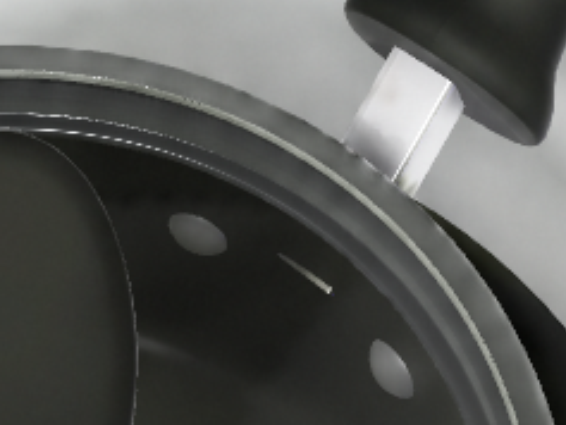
Pixel (509, 175) — depth, in cm?
47.2
Using depth, how far is pixel (411, 96) from pixel (469, 27), in cm?
1.7
How far does pixel (77, 216) lie from the point of view of this shot, in cm?
32.0
What's the camera depth reading for pixel (77, 259), in cm?
31.7
From this vantage point, how far off is pixel (220, 63), in cm?
48.2
Give me the range from the camera to pixel (524, 185). I need it in cm.
47.1
Tell me how far into the scene pixel (469, 27) sits, measured from the camera. I need it in cm.
38.4
From this vantage point, how far off is pixel (411, 96), in cm?
39.6
